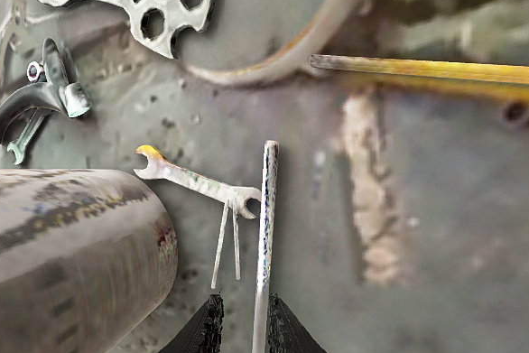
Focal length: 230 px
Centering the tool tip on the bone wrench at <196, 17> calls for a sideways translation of 2.7 cm to the left.
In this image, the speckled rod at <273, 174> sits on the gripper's right.
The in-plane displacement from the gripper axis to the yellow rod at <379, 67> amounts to 5.5 cm to the right and 9.5 cm up.
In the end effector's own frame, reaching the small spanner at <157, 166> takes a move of 5.6 cm to the left, 4.7 cm up and 6.5 cm forward.
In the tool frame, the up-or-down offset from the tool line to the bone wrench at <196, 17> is 12.7 cm up.
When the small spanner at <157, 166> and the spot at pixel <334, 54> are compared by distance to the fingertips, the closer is the small spanner at <157, 166>.
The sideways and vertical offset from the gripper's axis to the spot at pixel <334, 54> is 4.2 cm to the right and 10.4 cm up.
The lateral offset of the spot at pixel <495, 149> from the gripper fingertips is 10.3 cm to the right.
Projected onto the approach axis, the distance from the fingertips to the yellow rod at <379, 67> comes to 3.1 cm.
